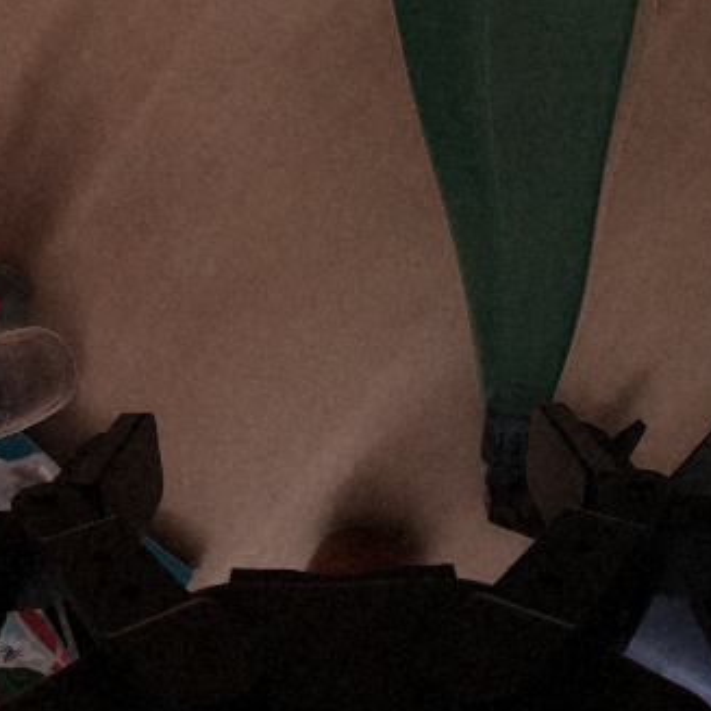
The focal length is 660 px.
**Check whether the distance from the camera to pixel (353, 214) is below 600 mm.**
yes

**Report the depth value at pixel (146, 490).**
137 mm

**Please determine how far apart pixel (298, 31) and pixel (118, 603) are.**
292 mm

**From where the camera sits, does pixel (707, 525) lie nearer than pixel (118, 603)?**
no

**Which is closer to where the photo was taken from, pixel (88, 459) or pixel (298, 31)?**
pixel (88, 459)

**For this image, determine the depth of pixel (40, 96).**
323 mm

**distance pixel (146, 490) and pixel (353, 214)**
207 mm

